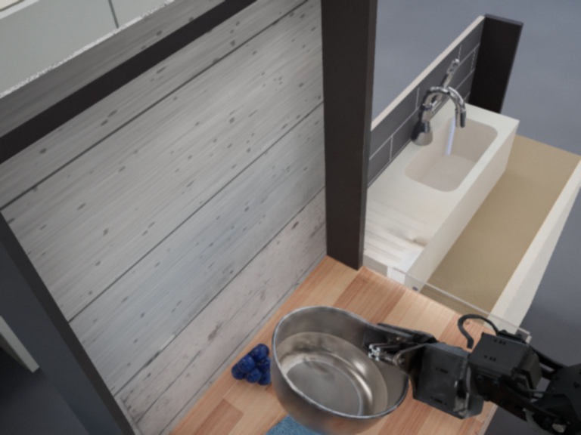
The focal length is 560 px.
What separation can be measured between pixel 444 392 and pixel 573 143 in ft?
4.645

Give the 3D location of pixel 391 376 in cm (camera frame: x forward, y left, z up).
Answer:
(48.9, -8.8, -13.9)

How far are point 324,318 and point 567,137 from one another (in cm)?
140.5

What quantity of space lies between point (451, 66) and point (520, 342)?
456mm

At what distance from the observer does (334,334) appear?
0.523 meters

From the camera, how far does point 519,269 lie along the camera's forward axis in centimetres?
76.9

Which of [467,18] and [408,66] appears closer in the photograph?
[408,66]

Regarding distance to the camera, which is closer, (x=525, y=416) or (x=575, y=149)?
(x=525, y=416)

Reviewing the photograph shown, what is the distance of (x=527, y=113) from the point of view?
172.7cm

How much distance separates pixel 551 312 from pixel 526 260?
0.537m

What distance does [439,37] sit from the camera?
6.811 ft

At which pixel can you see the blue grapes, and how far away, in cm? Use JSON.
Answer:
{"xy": [256, 369], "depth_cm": 56.8}

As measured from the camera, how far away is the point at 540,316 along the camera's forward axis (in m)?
1.227

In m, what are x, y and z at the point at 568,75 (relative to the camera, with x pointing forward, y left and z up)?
(1.854, -0.919, 0.469)

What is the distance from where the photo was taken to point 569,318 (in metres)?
1.219

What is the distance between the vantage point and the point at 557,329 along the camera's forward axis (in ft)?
3.943

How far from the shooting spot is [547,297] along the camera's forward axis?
1.259 m

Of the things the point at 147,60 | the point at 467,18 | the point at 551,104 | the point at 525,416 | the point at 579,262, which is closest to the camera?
the point at 147,60
